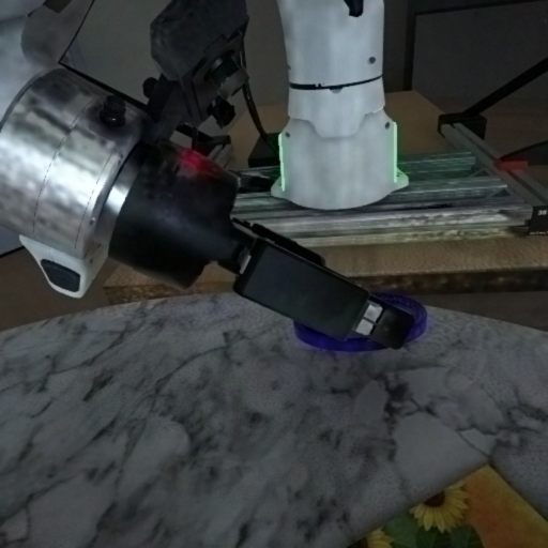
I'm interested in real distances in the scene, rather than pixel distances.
**Question:** distance between pixel (455, 138) and pixel (444, 268)? Roughly is fine.
**Answer:** My estimate is 0.39 metres.

**Question:** Along the viewing direction, how far away is pixel (455, 138)? Roughly is fine.
**Answer:** Close to 0.71 metres.

**Question:** Tell me how far into the scene pixel (315, 465) sits, measured from the camera. Roughly is fine.
**Answer:** 0.23 metres or so.

**Question:** Tell me the distance from the viewpoint to pixel (199, 246). Roughly is fine.
**Answer:** Roughly 0.20 metres.

**Question:** How far is pixel (444, 268) from where the picture was taken? Roughly is fine.
**Answer:** Pixel (444, 268) sits about 0.43 metres away.

**Question:** Could you work out the distance between pixel (113, 137) and pixel (188, 447)? Roughly is fine.
**Answer:** ~0.19 metres

